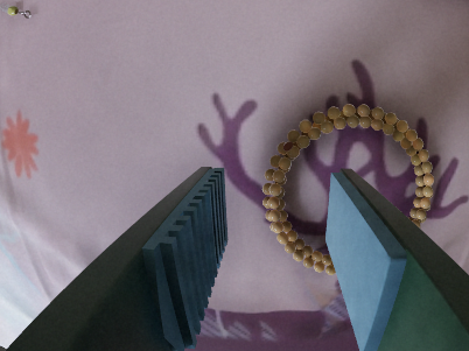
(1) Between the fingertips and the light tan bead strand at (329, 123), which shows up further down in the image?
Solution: The fingertips
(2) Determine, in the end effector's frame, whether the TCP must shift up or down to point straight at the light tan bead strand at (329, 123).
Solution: up
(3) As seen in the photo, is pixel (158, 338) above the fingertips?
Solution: No
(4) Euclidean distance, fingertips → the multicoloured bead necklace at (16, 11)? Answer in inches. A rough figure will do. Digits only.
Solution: 6
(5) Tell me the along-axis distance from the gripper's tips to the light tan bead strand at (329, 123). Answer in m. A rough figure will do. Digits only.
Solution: 0.01
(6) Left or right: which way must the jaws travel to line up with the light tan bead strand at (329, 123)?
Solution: right
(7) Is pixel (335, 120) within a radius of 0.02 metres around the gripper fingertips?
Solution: No
